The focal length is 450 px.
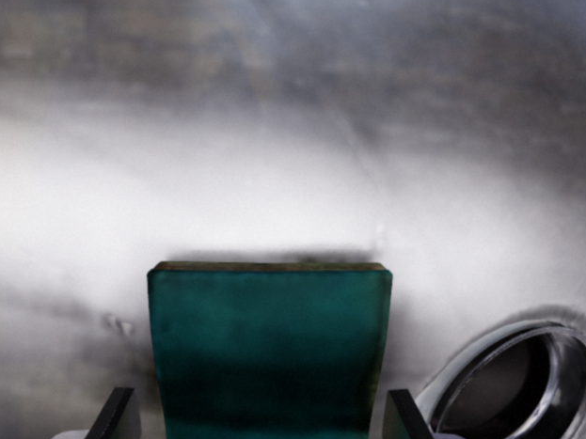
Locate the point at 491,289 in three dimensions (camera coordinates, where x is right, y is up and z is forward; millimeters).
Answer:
(80, -29, 167)

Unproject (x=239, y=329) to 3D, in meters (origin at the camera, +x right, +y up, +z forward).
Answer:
(-0.016, -0.034, 0.135)

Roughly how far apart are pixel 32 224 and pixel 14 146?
0.029m

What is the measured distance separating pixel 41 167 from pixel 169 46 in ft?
0.203

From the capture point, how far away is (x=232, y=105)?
0.143 metres

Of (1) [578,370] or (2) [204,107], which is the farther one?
(1) [578,370]

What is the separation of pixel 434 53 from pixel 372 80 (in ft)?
0.087

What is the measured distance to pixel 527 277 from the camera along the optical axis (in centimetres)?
16.8

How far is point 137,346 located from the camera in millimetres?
152

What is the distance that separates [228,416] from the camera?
0.140 metres

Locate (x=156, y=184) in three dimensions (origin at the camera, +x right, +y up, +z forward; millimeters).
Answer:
(-45, 11, 144)

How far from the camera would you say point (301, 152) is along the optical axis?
148 millimetres

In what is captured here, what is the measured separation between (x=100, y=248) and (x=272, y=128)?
7.3cm

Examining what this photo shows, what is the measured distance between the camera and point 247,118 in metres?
0.144

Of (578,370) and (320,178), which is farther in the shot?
(578,370)

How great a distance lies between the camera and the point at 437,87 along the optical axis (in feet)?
0.491

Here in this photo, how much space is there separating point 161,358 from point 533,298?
0.149 meters

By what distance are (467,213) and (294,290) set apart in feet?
0.240

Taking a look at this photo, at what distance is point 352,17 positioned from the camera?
0.142 meters

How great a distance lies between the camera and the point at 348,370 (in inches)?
5.57
